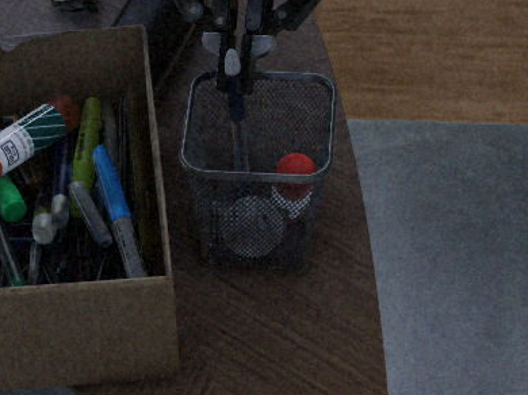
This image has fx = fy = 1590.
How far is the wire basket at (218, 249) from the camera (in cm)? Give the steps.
Physical size ≈ 13.8 cm
Edge pixels: (249, 269), (261, 70)
Apparent size = √((261 - 249)² + (269 - 70)²) = 199 px
Depth = focal length × physical size / apparent size = 1590 × 13.8 / 199 = 110.3 cm
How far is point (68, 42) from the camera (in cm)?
112.4
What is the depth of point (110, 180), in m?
1.069
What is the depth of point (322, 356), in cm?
106.2
